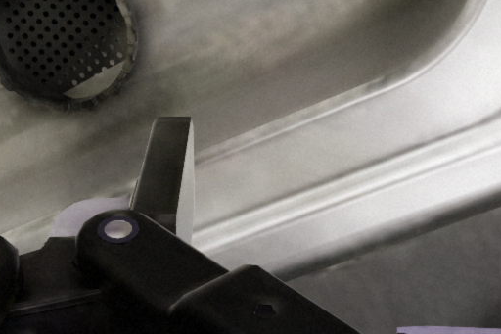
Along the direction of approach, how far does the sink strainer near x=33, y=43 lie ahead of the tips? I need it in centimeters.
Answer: ~21.5 centimeters
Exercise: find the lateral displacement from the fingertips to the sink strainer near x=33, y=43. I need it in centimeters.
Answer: 13.1 centimeters to the left
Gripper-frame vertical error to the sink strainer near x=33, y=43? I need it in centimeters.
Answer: 5.8 centimeters down
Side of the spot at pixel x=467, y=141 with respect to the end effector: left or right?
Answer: Right
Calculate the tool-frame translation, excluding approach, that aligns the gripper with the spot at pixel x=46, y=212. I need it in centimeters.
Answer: 9.9 centimeters to the left, then 7.3 centimeters down
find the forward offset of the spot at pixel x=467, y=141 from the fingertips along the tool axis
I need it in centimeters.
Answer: ~5.7 centimeters
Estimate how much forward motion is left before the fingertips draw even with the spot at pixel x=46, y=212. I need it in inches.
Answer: ~3.4 inches
